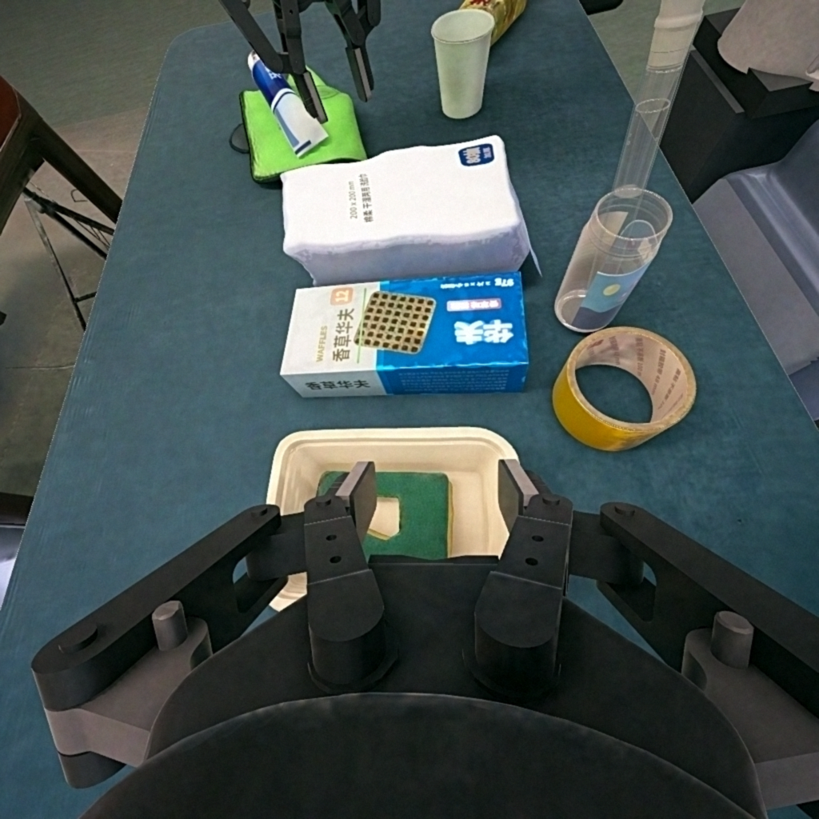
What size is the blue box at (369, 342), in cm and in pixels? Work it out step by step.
True size ≈ 21.1 cm
Edge pixels: (284, 349), (526, 331)
Apparent size = √((526 - 284)² + (349 - 331)²) = 243 px
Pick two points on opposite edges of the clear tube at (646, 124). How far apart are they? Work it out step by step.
True size ≈ 2.1 cm
Edge pixels: (630, 119), (664, 130)
Apparent size = √((664 - 630)² + (130 - 119)²) = 36 px
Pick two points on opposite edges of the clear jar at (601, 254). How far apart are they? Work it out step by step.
True size ≈ 5.5 cm
Edge pixels: (578, 241), (640, 277)
Apparent size = √((640 - 578)² + (277 - 241)²) = 72 px
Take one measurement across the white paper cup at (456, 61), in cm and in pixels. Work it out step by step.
True size ≈ 6.4 cm
Edge pixels: (436, 58), (487, 67)
Apparent size = √((487 - 436)² + (67 - 58)²) = 52 px
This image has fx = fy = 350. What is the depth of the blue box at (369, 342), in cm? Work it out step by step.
Depth = focal length · true size / apparent size = 350 · 21.1 / 243 = 30.4 cm
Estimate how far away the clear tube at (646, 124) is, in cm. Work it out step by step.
Depth = focal length · true size / apparent size = 350 · 2.1 / 36 = 20.4 cm
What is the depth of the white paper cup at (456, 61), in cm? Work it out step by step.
Depth = focal length · true size / apparent size = 350 · 6.4 / 52 = 43.1 cm
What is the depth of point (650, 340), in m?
0.28
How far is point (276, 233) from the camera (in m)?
0.45
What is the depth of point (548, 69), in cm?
50.3
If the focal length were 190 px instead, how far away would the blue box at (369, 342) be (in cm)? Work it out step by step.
Depth = focal length · true size / apparent size = 190 · 21.1 / 243 = 16.5 cm
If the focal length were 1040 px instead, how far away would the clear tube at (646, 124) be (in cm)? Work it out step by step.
Depth = focal length · true size / apparent size = 1040 · 2.1 / 36 = 60.7 cm
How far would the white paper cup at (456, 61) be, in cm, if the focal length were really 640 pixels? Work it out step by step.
Depth = focal length · true size / apparent size = 640 · 6.4 / 52 = 78.8 cm
